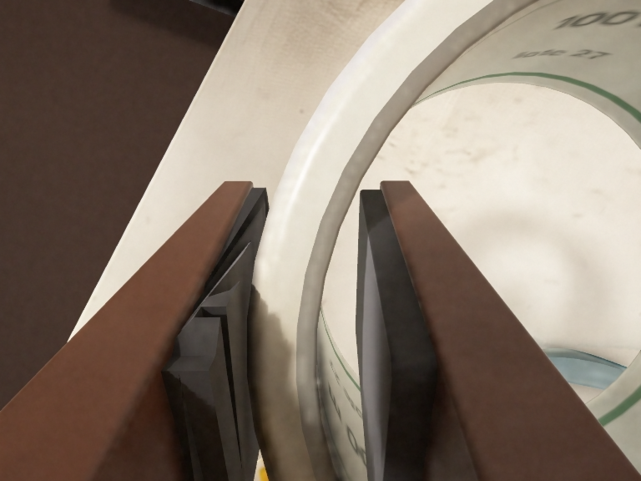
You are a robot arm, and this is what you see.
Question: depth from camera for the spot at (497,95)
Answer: 23.7 centimetres.

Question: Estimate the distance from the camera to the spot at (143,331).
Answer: 2.9 centimetres.

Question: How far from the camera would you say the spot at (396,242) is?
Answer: 4.3 centimetres.

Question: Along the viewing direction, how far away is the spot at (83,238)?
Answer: 98.7 centimetres.

